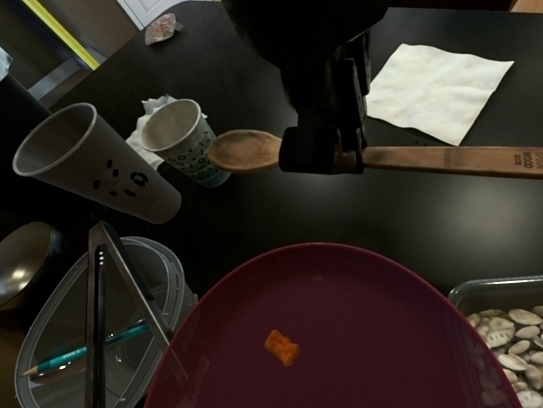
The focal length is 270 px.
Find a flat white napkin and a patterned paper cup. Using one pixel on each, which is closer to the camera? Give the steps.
Flat white napkin: at (405, 98), depth ≈ 40.6 cm
Patterned paper cup: at (185, 136), depth ≈ 32.6 cm
Comparison: 32.6 < 40.6
Closer to the camera: patterned paper cup
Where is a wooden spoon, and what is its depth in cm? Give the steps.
Location: (514, 158)
Edges: (487, 146), (487, 176)
Span in pixels = 176 - 146 = 30 px
True span ≈ 2.2 cm
Distance = focal length * true span / span in pixels = 270 * 2.2 / 30 = 19.8 cm
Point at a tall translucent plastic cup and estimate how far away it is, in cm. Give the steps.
Location: (69, 140)
Edges: (90, 199), (115, 131)
Span in pixels = sqrt((115 - 90)^2 + (199 - 131)^2) = 72 px
True span ≈ 8.5 cm
Distance = focal length * true span / span in pixels = 270 * 8.5 / 72 = 31.9 cm
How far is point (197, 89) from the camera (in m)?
0.583
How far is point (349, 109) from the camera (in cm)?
15.2
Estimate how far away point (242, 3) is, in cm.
9.6
